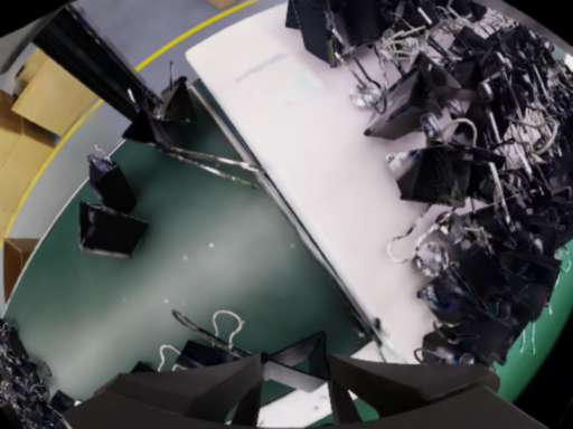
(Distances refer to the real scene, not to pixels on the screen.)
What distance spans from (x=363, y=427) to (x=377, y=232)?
0.423 feet

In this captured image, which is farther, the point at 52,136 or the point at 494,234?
the point at 52,136

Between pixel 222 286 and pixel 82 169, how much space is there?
4.423ft

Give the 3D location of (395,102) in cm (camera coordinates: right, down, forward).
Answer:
(6.0, -6.2, 11.1)

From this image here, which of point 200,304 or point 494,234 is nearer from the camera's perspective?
point 494,234

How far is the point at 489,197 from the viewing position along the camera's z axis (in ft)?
0.328

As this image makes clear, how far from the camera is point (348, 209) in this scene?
143 mm

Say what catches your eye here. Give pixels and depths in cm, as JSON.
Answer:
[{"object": "clip", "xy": [313, 380], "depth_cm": 8.8}]

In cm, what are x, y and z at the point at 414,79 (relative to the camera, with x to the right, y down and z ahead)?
(6.6, -7.0, 9.7)

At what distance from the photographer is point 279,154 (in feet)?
0.479

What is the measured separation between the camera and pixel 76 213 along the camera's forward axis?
0.164 meters

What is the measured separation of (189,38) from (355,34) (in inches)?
53.90

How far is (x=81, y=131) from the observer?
3.154ft

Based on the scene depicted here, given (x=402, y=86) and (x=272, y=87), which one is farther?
(x=272, y=87)

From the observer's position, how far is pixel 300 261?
0.159m

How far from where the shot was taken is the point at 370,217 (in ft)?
0.466

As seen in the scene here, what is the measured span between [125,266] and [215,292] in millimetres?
81

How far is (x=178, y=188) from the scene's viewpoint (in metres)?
0.165
